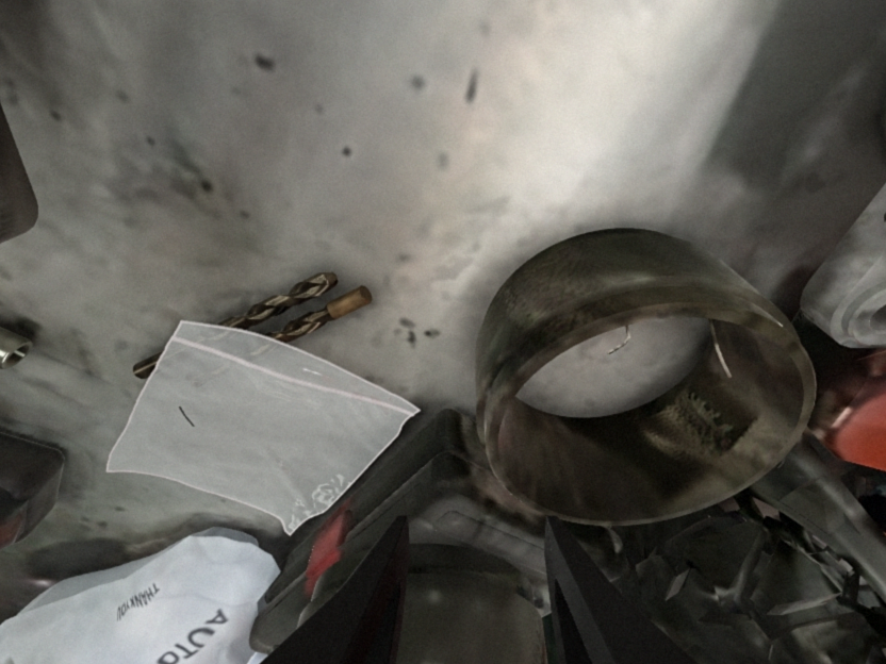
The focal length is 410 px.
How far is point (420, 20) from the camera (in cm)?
12.5
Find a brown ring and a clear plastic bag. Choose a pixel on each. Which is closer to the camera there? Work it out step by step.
Brown ring: pixel (751, 363), depth ≈ 15.7 cm
Clear plastic bag: pixel (208, 378), depth ≈ 18.1 cm
Comparison: 15.7 < 18.1
Closer to the camera: brown ring
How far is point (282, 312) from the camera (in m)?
0.173
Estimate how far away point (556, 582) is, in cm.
10.4
